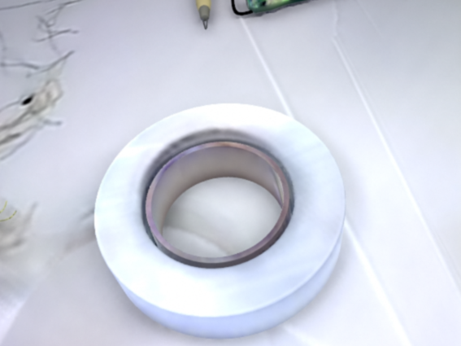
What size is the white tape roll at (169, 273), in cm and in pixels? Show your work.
Actual size ~ 13.9 cm
Edges: (94, 221), (344, 221)
Apparent size = 344 - 94 = 250 px
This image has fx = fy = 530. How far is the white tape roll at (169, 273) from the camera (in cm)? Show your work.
Distance from the camera = focal length * actual size / apparent size = 530 * 13.9 / 250 = 29.5 cm
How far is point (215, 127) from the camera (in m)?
0.33
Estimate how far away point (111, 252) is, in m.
0.29
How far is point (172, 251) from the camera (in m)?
0.29
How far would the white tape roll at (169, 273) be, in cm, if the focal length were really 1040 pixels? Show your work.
Distance from the camera = focal length * actual size / apparent size = 1040 * 13.9 / 250 = 57.8 cm
